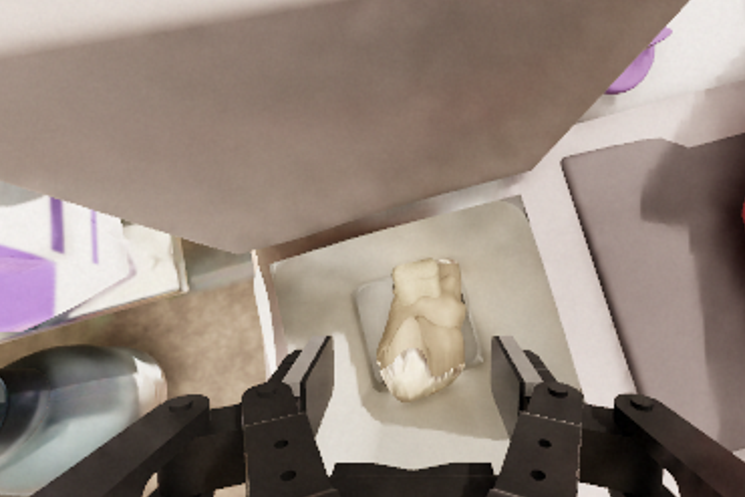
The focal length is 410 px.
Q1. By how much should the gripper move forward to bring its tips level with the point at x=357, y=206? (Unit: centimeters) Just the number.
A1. 8.6

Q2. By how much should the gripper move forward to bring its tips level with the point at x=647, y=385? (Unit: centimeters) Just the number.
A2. 8.3

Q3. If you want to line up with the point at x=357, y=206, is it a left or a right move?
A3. left

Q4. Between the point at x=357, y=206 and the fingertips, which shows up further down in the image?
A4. the fingertips

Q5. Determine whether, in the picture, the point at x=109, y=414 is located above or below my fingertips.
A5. below

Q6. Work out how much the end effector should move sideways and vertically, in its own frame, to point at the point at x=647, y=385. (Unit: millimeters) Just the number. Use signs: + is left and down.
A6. [-136, 53]

